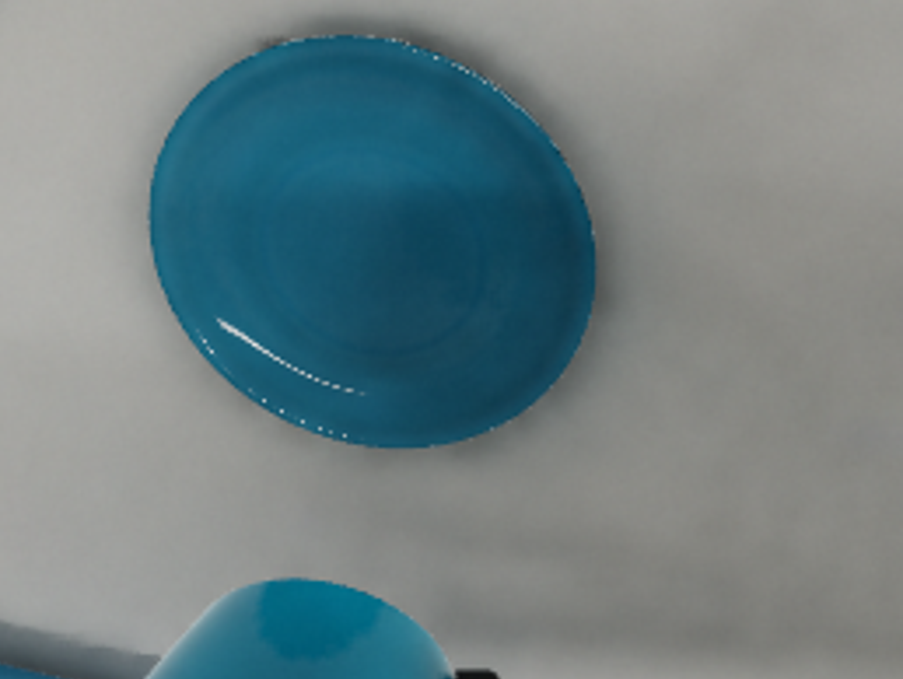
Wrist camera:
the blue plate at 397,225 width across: 9.8cm
